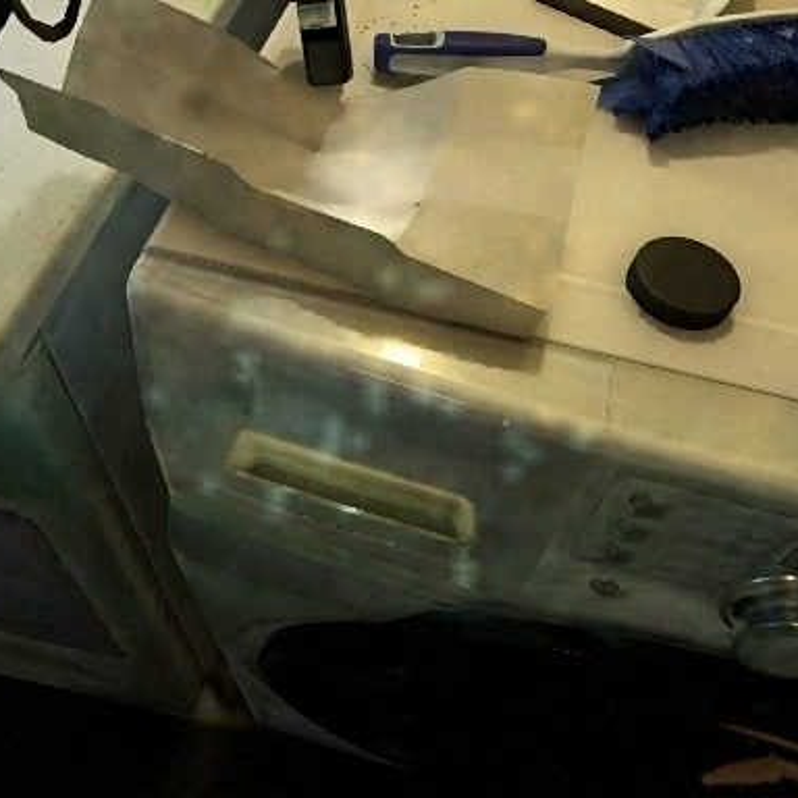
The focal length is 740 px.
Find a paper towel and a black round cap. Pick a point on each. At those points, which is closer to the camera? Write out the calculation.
Paper towel: pixel (501, 267), depth ~ 31.4 cm
Black round cap: pixel (711, 287), depth ~ 34.7 cm
Compare the depths: 31.4 < 34.7
Closer to the camera: paper towel
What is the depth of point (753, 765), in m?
0.571
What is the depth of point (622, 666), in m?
0.407
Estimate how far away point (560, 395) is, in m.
0.317
